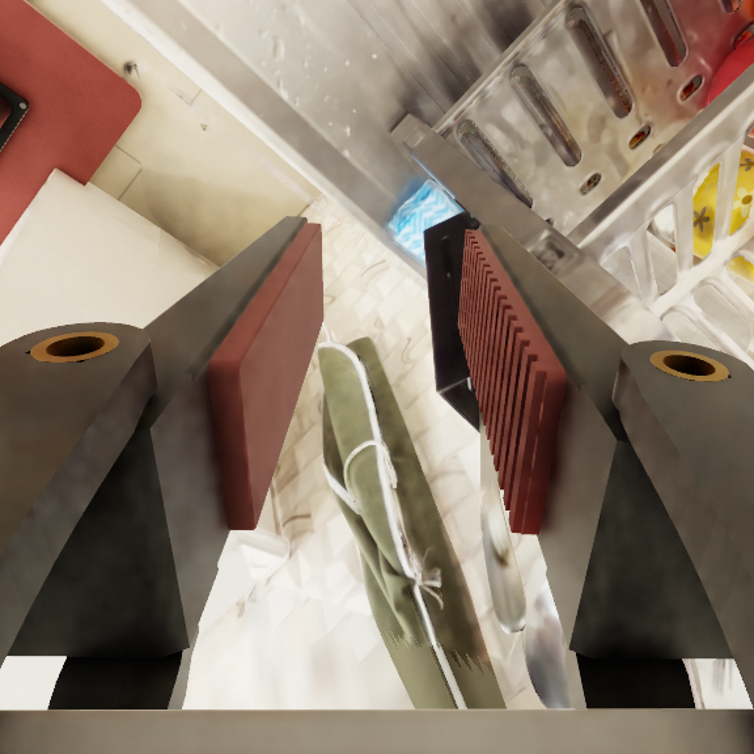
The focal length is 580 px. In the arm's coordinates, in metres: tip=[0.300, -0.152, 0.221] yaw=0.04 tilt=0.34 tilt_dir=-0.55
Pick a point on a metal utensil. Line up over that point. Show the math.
Metal utensil: at (516, 613)
Where the gripper would land: (256, 47)
Error right in the picture ≈ 0.054 m
Error up in the picture ≈ -0.149 m
Picture right, in the arm's axes = (cos(yaw), sin(yaw)) = (cos(0.04), sin(0.04)) = (0.999, 0.040)
Picture up, in the arm's axes = (-sin(yaw), cos(yaw)) = (-0.040, 0.999)
Move = error right × picture right + error up × picture up = 0.054 × (0.999, 0.040) + (-0.149) × (-0.040, 0.999) = (0.060, -0.147) m
Target = tip + move = (0.300, -0.152) + (0.060, -0.147) = (0.360, -0.299) m
Distance to move = √(0.060² + (-0.147)²) = 0.159 m
Lined up before the move (within 0.02 m)? 0.159 ≥ 0.02, so no
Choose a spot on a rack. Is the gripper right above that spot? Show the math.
Rack: at (708, 45)
Where the gripper would land: (256, 47)
Error right in the picture ≈ 0.315 m
Error up in the picture ≈ 0.011 m
Picture right, in the arm's axes = (cos(yaw), sin(yaw)) = (cos(0.04), sin(0.04)) = (0.999, 0.040)
Picture up, in the arm's axes = (-sin(yaw), cos(yaw)) = (-0.040, 0.999)
Move = error right × picture right + error up × picture up = 0.315 × (0.999, 0.040) + 0.011 × (-0.040, 0.999) = (0.314, 0.024) m
Target = tip + move = (0.300, -0.152) + (0.314, 0.024) = (0.614, -0.128) m
Distance to move = √(0.314² + 0.024²) = 0.315 m
Lined up (within 0.02 m)? 0.315 ≥ 0.02, so no
